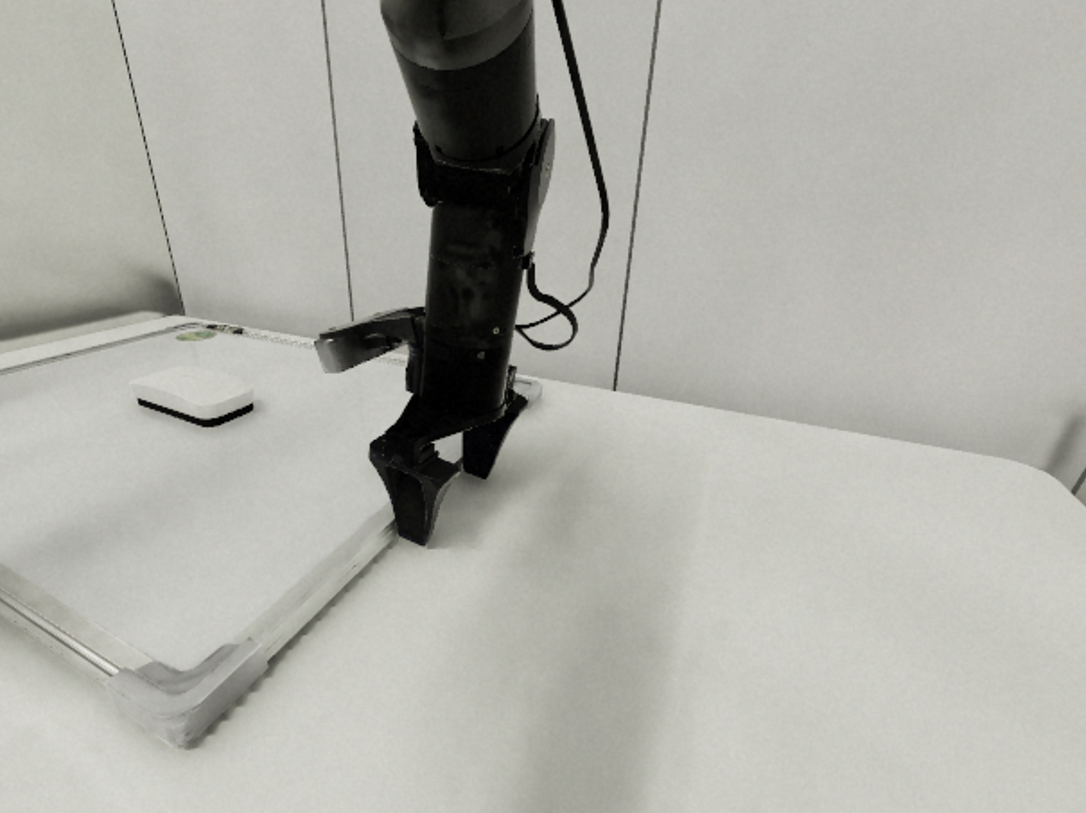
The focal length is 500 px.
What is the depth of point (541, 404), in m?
0.557
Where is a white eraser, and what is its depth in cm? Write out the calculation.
Pixel: (196, 401)
Edges: (132, 379), (253, 409)
Span in pixels = sqrt((253 - 132)**2 + (409 - 379)**2) = 125 px
Real span ~ 12.6 cm
Depth = focal length * real span / span in pixels = 500 * 12.6 / 125 = 50.4 cm
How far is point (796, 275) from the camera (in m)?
0.491
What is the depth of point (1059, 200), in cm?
38.7
